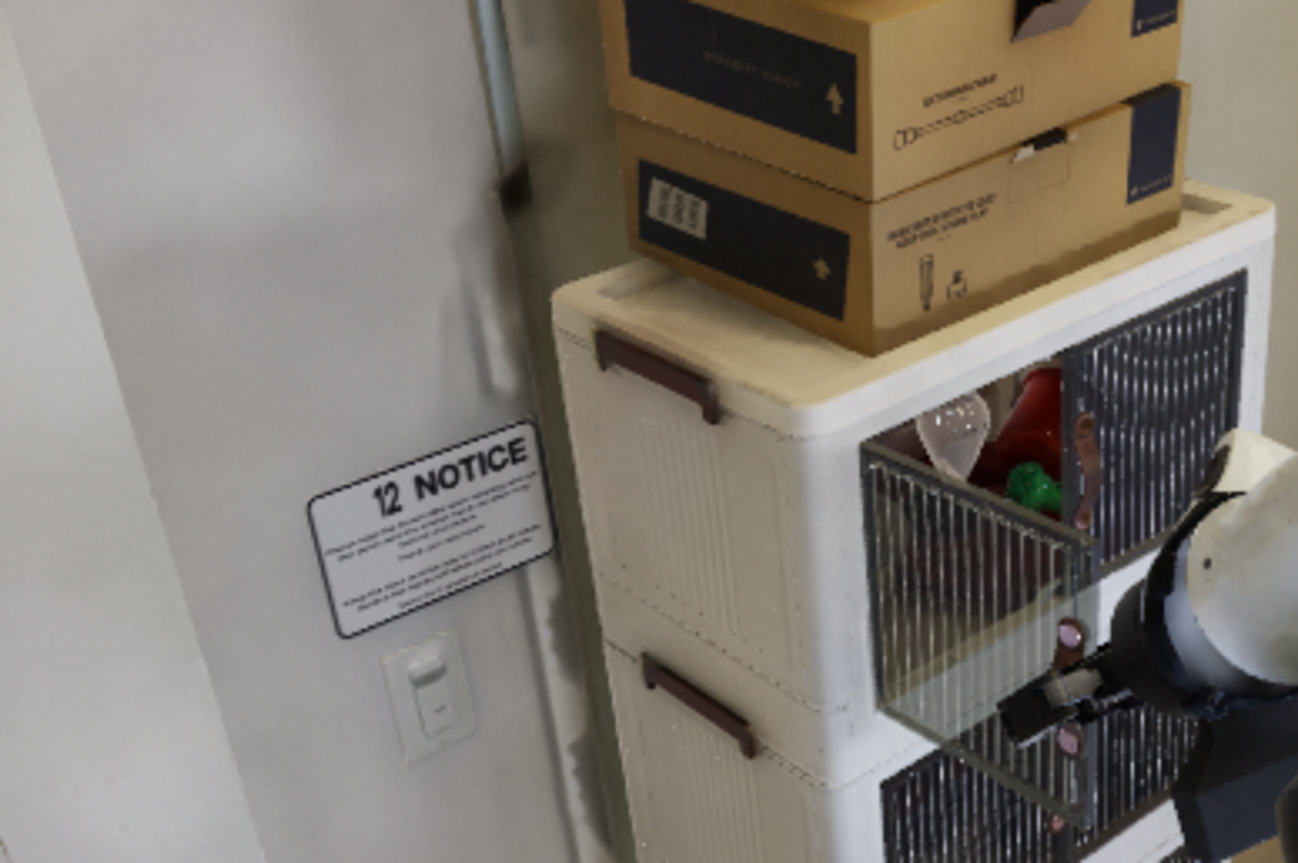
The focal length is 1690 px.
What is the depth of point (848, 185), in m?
1.04
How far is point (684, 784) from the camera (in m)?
1.32
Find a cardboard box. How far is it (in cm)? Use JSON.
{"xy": [771, 88], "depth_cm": 105.9}
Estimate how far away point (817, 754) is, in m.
1.15
